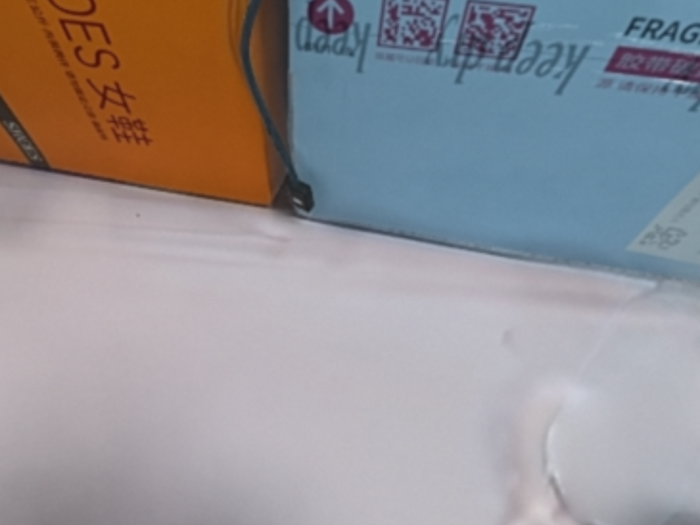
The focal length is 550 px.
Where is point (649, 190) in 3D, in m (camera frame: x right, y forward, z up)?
(0.133, 0.263, 0.035)

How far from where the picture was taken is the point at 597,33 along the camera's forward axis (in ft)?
0.634

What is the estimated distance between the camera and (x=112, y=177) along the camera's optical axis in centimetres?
32.7

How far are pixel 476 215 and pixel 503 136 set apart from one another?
0.201ft

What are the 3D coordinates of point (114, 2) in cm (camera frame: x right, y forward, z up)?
(-9.6, 20.2, 10.7)

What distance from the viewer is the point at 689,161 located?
243 mm

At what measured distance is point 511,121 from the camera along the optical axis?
9.31 inches

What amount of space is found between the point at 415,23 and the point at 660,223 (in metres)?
0.163

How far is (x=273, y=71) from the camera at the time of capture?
0.251 metres

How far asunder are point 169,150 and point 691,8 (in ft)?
0.781

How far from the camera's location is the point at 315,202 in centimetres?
31.2

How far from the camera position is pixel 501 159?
260 millimetres

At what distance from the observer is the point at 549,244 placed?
1.019ft

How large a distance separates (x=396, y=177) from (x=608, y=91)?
0.102 metres

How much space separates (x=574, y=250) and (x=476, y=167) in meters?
0.083

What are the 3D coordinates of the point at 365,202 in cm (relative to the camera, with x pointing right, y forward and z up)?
(0.7, 30.3, 3.5)

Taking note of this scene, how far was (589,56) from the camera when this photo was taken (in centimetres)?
20.2
